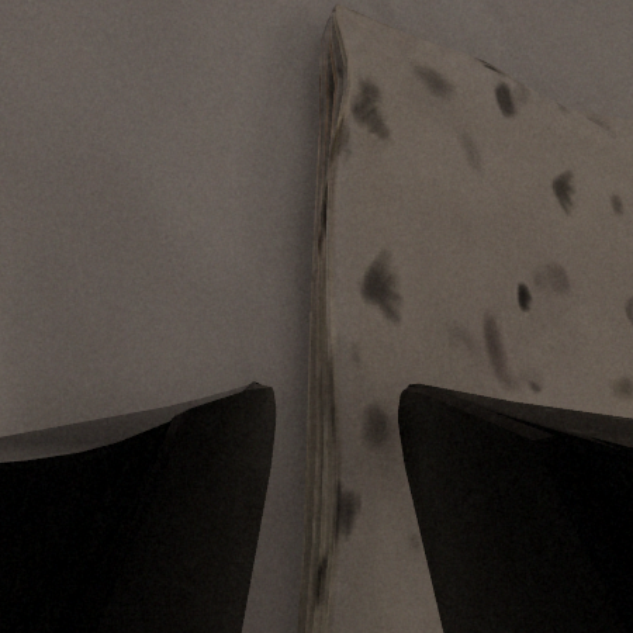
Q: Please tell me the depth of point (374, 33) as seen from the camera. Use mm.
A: 146 millimeters or so.
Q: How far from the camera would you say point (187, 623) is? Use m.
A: Estimated at 0.038 meters.
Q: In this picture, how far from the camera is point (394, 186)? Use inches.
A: The camera is 4.8 inches from point (394, 186).
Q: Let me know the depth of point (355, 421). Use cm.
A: Depth: 9.5 centimeters.
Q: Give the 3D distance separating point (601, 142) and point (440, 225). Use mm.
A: My estimate is 121 millimeters.
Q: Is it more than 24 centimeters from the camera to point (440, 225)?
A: No
